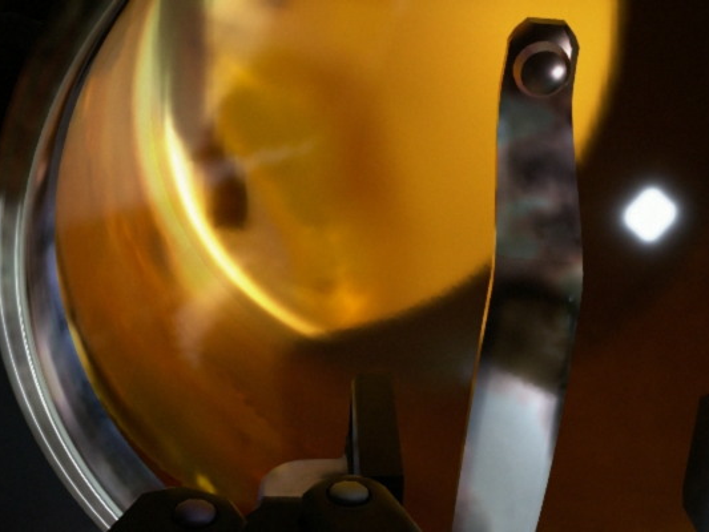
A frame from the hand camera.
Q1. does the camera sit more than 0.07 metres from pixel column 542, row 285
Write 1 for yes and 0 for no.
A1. 1

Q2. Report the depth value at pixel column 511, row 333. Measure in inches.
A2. 6 inches

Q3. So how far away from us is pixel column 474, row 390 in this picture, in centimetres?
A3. 17 centimetres

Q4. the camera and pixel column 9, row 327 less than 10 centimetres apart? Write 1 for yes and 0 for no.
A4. 0

